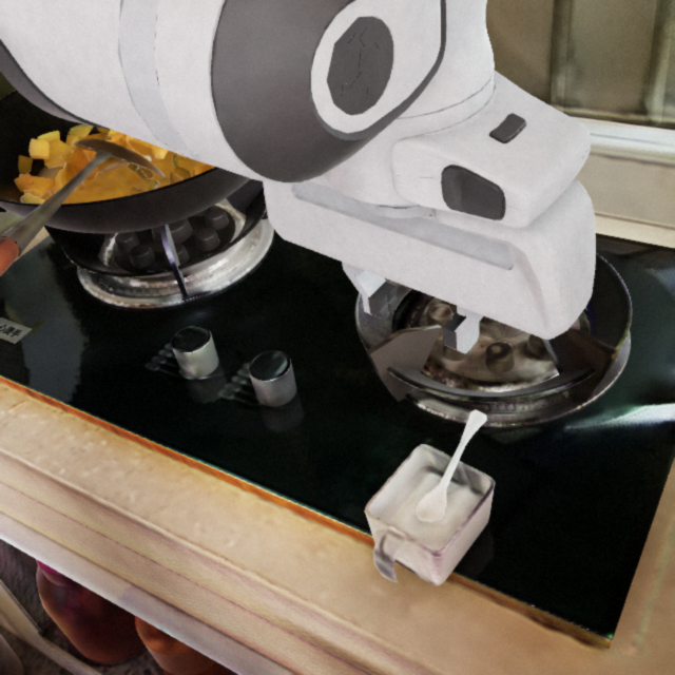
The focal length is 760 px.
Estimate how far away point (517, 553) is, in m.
0.54
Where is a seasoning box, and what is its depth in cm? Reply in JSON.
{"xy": [474, 496], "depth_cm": 55.0}
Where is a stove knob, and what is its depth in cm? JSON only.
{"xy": [204, 357], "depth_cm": 70.5}
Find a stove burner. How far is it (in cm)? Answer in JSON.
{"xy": [255, 208], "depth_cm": 86.2}
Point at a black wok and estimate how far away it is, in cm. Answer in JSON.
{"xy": [164, 211], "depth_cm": 68.9}
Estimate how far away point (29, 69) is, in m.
0.31
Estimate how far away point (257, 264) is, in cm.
84.3
